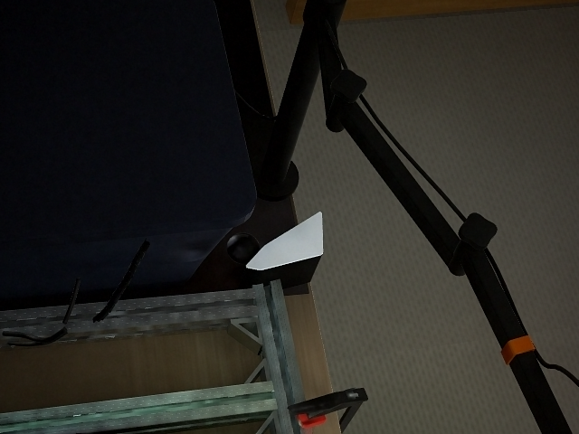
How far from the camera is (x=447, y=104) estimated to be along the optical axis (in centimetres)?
300.9

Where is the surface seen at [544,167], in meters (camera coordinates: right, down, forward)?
(0.517, -0.100, 2.970)

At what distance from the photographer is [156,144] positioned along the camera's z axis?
1.701m

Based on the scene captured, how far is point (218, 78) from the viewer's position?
5.775ft

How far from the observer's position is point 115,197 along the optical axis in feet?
5.439

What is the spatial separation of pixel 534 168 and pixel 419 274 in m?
0.368

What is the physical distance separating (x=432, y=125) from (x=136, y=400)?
1.389 metres

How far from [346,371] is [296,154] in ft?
1.543

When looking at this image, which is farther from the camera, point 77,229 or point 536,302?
point 536,302

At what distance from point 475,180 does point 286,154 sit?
1.116 meters

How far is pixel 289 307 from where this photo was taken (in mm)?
1871

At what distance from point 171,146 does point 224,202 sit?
0.095 meters

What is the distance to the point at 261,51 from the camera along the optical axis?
6.740ft

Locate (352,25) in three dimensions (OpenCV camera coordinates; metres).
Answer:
(0.132, -0.402, 3.071)

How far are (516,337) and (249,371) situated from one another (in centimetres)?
50.9

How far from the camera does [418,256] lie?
2.810 m

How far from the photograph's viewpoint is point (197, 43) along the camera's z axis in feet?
5.836

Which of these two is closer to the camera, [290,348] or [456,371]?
[290,348]

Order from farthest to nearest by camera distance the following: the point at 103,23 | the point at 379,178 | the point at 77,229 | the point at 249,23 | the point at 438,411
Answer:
the point at 379,178
the point at 438,411
the point at 249,23
the point at 103,23
the point at 77,229

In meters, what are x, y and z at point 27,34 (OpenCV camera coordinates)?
(-0.312, -0.217, 1.742)

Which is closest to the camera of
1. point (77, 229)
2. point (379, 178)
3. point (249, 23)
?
point (77, 229)

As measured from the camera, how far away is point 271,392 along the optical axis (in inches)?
69.84

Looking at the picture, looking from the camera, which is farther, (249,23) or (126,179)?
(249,23)
